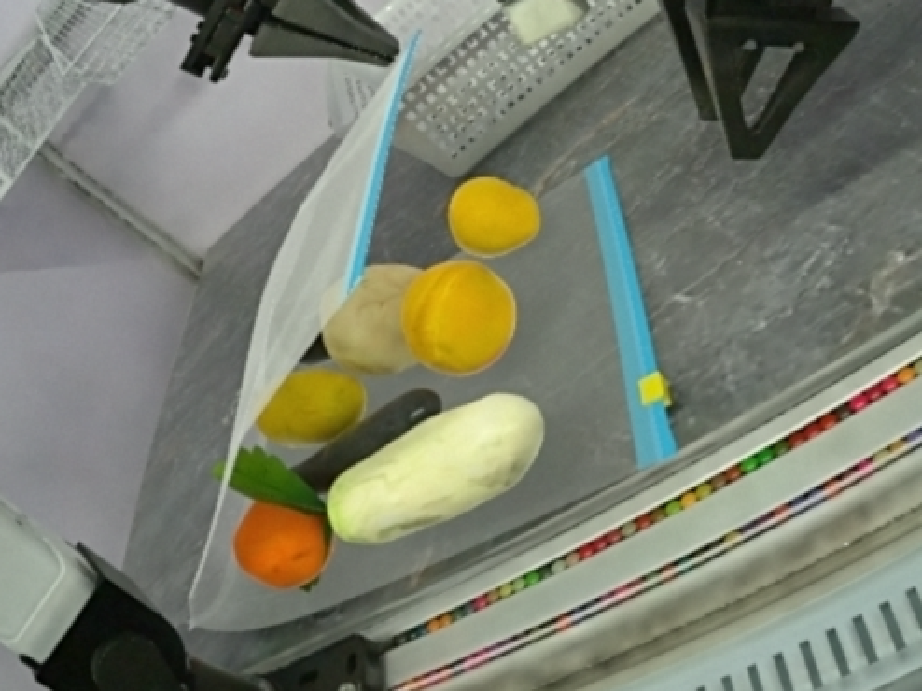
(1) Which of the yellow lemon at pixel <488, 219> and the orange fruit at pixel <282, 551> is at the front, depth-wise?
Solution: the orange fruit
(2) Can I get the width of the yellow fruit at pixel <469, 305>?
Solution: around 62 millimeters
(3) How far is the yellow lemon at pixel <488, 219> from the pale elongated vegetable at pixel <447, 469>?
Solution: around 190 millimeters
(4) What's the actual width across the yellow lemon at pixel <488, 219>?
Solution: around 57 millimeters
